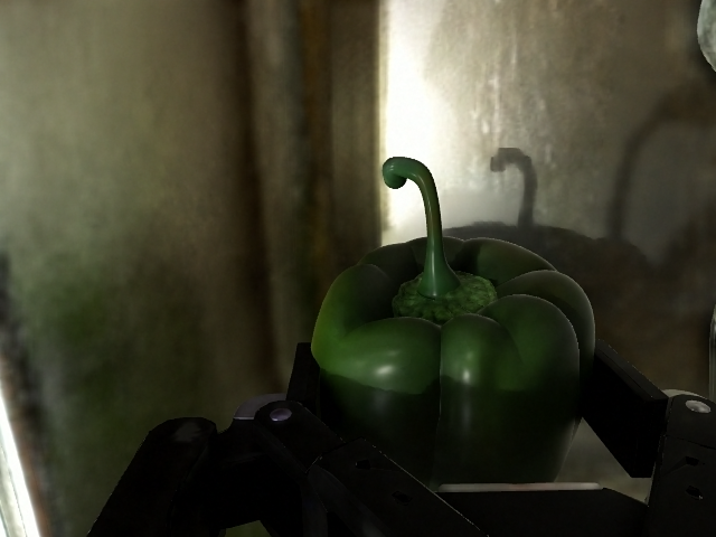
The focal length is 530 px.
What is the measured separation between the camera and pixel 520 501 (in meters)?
0.090

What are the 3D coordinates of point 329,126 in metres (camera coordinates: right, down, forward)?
(-0.011, -0.056, 0.207)

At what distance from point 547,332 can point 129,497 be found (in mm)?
90

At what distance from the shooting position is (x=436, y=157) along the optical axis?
198 millimetres

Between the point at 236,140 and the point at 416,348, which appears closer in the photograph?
the point at 416,348

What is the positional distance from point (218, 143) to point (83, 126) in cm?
5.5

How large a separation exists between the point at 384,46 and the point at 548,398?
0.139 meters

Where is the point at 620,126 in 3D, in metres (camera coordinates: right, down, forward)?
(0.089, -0.048, 0.179)

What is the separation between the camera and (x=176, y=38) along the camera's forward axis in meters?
0.151

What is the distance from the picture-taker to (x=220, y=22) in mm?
171

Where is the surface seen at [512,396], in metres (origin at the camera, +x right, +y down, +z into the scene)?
(0.034, 0.028, 0.115)

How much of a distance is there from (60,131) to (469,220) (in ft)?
0.451

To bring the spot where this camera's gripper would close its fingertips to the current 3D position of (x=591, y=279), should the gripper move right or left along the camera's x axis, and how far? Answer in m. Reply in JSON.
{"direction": "right", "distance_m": 0.058}

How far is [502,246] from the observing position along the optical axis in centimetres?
16.0

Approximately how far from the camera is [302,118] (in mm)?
206

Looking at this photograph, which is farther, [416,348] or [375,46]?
[375,46]

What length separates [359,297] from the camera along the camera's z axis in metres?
0.140

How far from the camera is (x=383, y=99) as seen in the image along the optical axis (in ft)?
0.651

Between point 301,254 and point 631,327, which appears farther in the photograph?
point 301,254

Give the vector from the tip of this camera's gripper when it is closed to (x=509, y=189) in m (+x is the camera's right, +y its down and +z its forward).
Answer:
(0.028, -0.057, 0.025)

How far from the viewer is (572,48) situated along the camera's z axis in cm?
17.7

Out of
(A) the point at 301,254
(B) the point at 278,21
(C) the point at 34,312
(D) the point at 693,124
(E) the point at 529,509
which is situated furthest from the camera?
(A) the point at 301,254

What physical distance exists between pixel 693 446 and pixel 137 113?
14.6 cm

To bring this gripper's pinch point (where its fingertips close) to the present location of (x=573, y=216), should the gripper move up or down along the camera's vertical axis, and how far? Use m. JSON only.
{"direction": "up", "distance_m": 0.047}

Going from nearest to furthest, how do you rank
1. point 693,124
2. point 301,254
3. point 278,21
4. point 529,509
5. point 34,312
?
point 529,509, point 34,312, point 693,124, point 278,21, point 301,254

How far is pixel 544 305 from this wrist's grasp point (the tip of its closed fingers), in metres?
0.052

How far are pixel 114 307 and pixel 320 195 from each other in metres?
0.100
